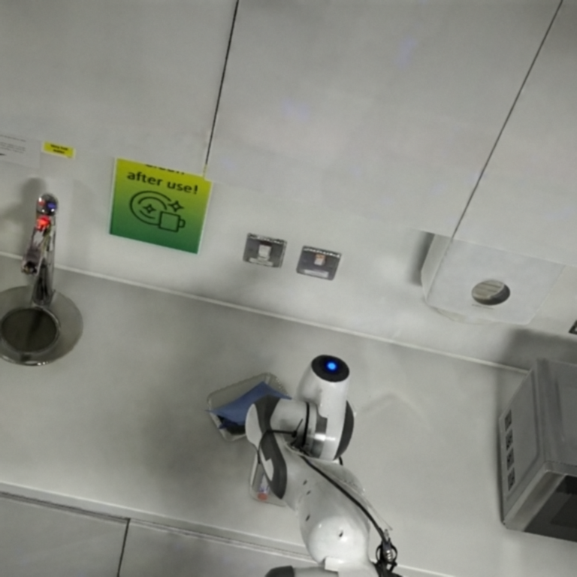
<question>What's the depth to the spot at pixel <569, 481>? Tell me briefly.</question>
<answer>2.10 m or so.</answer>
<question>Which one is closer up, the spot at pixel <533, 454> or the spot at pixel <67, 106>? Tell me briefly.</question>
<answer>That's the spot at pixel <67, 106>.</answer>
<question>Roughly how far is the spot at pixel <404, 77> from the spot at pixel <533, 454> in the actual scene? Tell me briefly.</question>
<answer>Estimated: 0.89 m.</answer>
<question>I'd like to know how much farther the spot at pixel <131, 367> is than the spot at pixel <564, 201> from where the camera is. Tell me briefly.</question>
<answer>Approximately 0.56 m.</answer>
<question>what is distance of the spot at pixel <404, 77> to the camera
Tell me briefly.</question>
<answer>Depth: 1.65 m.</answer>
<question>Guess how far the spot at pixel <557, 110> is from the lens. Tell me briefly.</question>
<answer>Roughly 1.66 m.</answer>
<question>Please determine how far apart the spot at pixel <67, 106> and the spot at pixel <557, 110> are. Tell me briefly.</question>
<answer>Close to 0.79 m.</answer>
